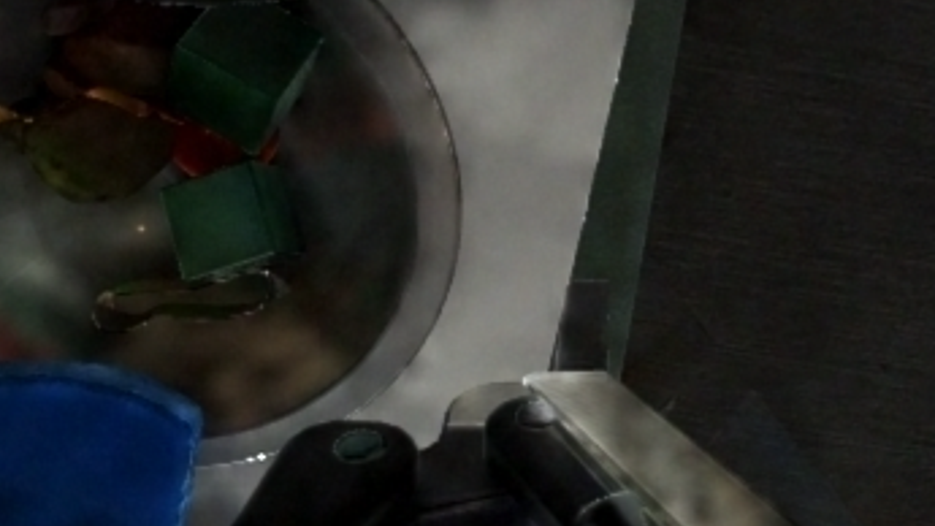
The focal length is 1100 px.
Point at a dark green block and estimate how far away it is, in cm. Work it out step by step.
Location: (258, 85)
Edges: (184, 36), (296, 97)
Apparent size = sqrt((296 - 184)^2 + (97 - 36)^2) = 128 px
Actual size: about 3.5 cm
Distance = focal length * actual size / apparent size = 1100 * 3.5 / 128 = 30.1 cm
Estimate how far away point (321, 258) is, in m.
0.349
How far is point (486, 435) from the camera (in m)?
0.117
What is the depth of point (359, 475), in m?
0.108
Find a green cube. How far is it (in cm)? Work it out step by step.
Location: (234, 229)
Edges: (173, 238), (294, 203)
Apparent size = sqrt((294 - 173)^2 + (238 - 203)^2) = 126 px
Actual size: about 3.8 cm
Distance = focal length * actual size / apparent size = 1100 * 3.8 / 126 = 33.2 cm
